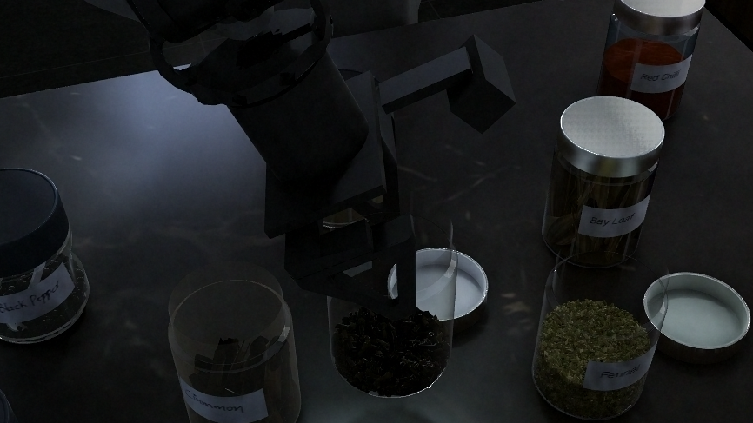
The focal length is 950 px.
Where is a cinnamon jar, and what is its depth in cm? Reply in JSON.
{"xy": [222, 331], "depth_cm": 66.8}
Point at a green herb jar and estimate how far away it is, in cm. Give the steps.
Pixel: (623, 291)
Endpoints: (576, 417), (622, 233)
Span in pixels = √((622 − 576)² + (417 − 233)²) = 190 px
True span ≈ 13.1 cm
Depth = focal length × true span / span in pixels = 950 × 13.1 / 190 = 65.5 cm
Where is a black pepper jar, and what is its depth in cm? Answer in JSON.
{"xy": [47, 313], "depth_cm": 69.4}
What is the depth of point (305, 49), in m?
0.440
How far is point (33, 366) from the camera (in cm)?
70.1
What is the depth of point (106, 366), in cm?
70.0
